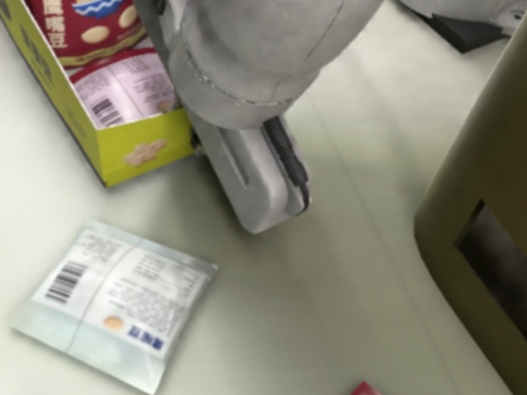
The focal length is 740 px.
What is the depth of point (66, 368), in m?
0.490
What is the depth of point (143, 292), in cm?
50.8
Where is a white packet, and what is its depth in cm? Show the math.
Pixel: (92, 288)
Edge pixels: (53, 266), (181, 329)
Apparent size = √((181 - 53)² + (329 - 266)²) = 143 px
Physical size ≈ 10.4 cm
Depth = focal length · physical size / apparent size = 740 · 10.4 / 143 = 53.8 cm
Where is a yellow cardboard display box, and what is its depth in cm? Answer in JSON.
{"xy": [168, 132], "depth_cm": 55.9}
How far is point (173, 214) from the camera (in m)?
0.576
